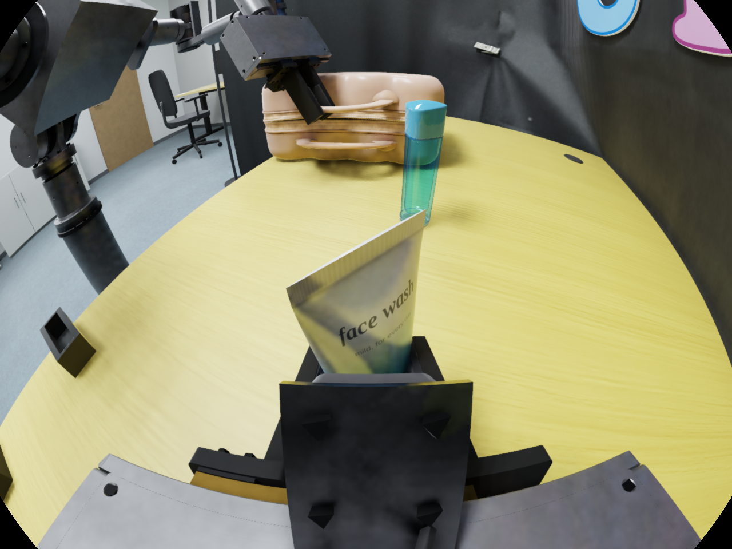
Operator: For this image, determine the depth of the translucent bottle at x=414, y=185.
A: 0.285 meters
B: 0.192 meters
Robot: A
Operator: i need the depth for pixel x=408, y=542
A: 0.008 meters
B: 0.004 meters
C: 0.016 meters
D: 0.033 meters
Robot: D
Operator: camera to pixel x=520, y=193 distance pls
A: 1.812 meters
B: 3.834 meters
C: 0.405 meters
D: 0.856 meters
Robot: C
Operator: Please report how much more distance separates the camera from pixel x=648, y=140 than from pixel x=641, y=402.
A: 0.190 meters
B: 0.119 meters
Robot: A
Operator: What distance is pixel x=500, y=209 from the camera at?
A: 0.239 meters
B: 0.555 meters
C: 0.846 meters
D: 0.365 meters
Robot: D
